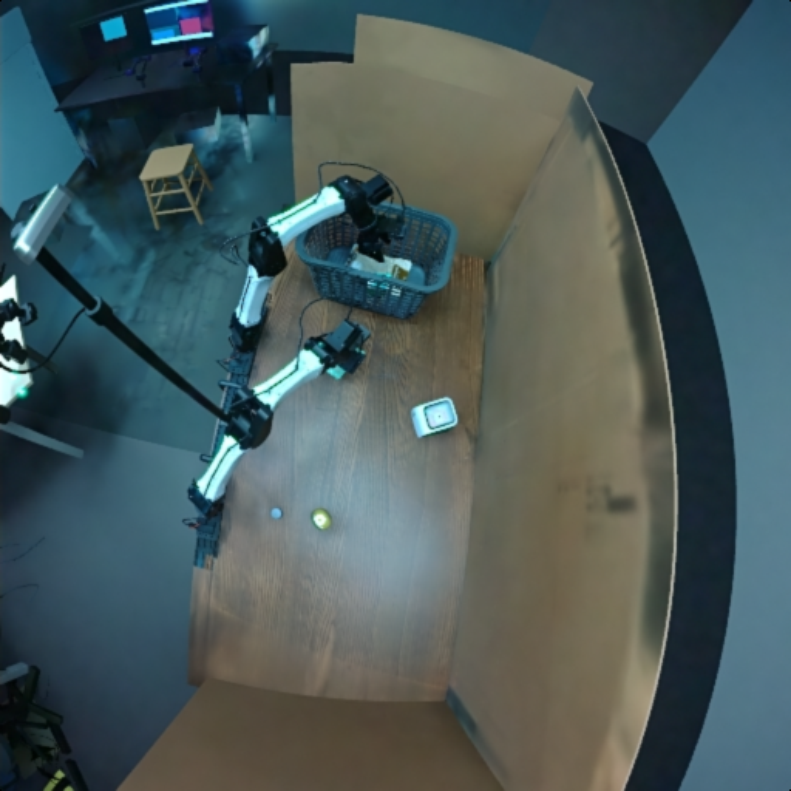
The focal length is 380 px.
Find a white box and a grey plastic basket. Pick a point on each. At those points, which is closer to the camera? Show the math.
White box: pixel (428, 422), depth: about 111.7 cm
Grey plastic basket: pixel (340, 254), depth: about 128.7 cm
Compare the depths: 111.7 < 128.7
Closer to the camera: white box
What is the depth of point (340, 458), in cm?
111.4
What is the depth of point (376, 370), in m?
1.209
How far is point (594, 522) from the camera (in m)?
0.520
